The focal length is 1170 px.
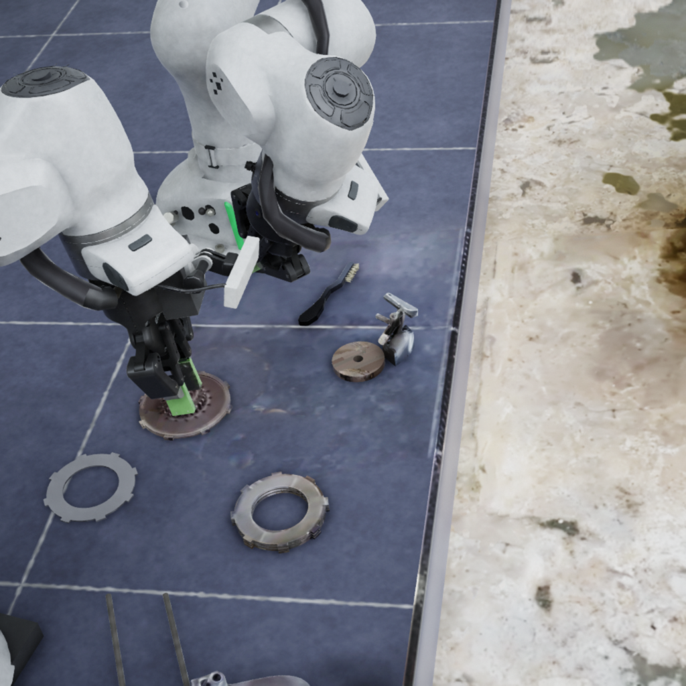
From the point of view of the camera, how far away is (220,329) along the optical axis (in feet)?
4.938

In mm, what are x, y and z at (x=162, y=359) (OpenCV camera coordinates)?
(-170, 15, 1106)

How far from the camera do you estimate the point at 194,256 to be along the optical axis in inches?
41.48

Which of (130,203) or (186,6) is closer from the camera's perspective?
(130,203)

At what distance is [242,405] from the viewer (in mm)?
1393

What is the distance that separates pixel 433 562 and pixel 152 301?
435 mm

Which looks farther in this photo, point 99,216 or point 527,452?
point 527,452

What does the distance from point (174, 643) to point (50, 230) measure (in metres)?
0.412

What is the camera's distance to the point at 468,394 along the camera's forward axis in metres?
1.627

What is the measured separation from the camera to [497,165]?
2.054 metres

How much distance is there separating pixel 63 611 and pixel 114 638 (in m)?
0.106

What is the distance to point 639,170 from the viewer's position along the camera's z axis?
1.992m

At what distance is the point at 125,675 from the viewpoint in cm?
112.5

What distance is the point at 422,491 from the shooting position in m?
1.262

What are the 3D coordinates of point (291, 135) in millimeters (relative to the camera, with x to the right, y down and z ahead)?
(-47, -192, 1085)

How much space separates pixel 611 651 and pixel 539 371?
18.35 inches

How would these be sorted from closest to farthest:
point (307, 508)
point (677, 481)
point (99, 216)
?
point (99, 216) → point (307, 508) → point (677, 481)
